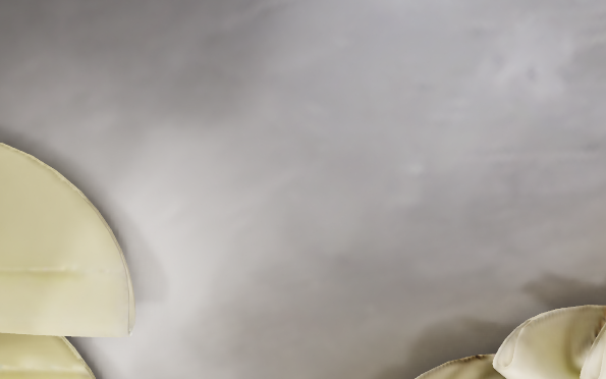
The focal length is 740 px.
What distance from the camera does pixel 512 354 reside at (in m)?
0.14

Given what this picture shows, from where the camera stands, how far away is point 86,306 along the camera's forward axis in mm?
148

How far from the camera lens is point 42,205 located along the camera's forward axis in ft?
0.49

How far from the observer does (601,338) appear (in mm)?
134

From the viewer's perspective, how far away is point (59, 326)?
0.15m

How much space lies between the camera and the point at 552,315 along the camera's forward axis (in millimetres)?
143

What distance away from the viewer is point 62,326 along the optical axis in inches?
5.77

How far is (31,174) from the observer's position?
15.2cm

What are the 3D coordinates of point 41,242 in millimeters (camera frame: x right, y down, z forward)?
(-54, 11, 149)

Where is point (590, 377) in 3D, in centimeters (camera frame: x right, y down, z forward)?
(4.9, 3.2, 13.1)

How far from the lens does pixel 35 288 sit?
0.483 feet
